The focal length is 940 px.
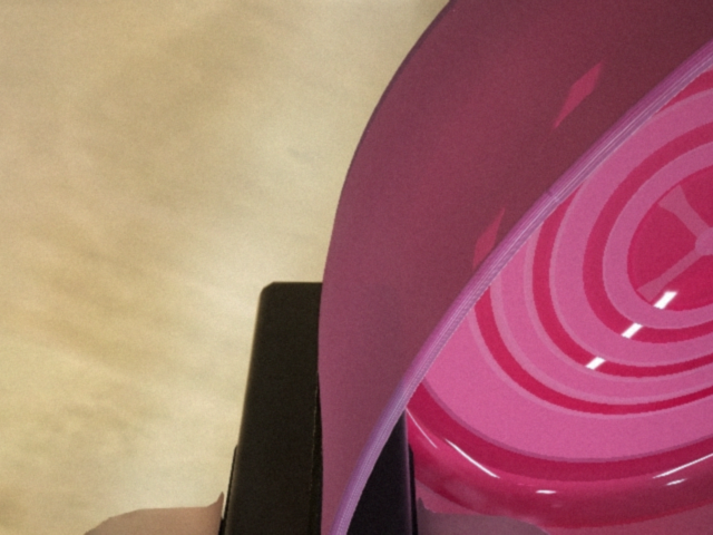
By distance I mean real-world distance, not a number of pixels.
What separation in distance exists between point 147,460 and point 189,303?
0.04 metres

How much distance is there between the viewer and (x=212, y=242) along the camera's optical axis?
7.42 inches

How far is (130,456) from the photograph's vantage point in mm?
215

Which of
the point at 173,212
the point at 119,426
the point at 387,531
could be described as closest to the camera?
the point at 387,531

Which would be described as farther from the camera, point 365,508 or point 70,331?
point 70,331

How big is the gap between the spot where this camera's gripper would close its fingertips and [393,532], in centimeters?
3.4

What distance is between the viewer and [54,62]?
0.16 metres

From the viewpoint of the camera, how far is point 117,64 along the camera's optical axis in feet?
0.54

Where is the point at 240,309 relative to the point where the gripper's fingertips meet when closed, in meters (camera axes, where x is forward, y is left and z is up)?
(0.101, 0.022, 0.000)

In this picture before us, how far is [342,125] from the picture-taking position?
0.18 meters

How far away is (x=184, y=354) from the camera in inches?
7.97

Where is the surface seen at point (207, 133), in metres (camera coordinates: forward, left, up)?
(0.175, 0.028, 0.025)

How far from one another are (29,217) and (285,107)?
5.2cm

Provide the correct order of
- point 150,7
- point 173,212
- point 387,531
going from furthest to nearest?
point 173,212
point 150,7
point 387,531

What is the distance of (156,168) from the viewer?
0.18m

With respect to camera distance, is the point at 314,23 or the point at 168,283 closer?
the point at 314,23

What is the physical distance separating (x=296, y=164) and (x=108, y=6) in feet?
0.15

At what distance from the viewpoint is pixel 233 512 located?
0.219 ft

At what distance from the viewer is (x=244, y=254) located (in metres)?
0.19

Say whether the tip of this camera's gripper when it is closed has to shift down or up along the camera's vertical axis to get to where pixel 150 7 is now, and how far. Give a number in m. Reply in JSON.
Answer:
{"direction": "up", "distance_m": 0.054}

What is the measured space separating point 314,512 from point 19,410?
0.15 metres

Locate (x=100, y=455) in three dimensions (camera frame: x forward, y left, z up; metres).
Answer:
(0.212, 0.058, -0.043)

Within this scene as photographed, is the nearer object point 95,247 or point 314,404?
point 314,404

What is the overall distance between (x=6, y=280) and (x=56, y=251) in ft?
0.04

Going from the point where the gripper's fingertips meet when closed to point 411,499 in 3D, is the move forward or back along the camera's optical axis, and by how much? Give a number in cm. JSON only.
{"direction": "back", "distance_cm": 2.7}

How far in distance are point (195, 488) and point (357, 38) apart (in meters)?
0.12

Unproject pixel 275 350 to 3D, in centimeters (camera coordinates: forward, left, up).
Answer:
(8.1, 0.7, -0.7)
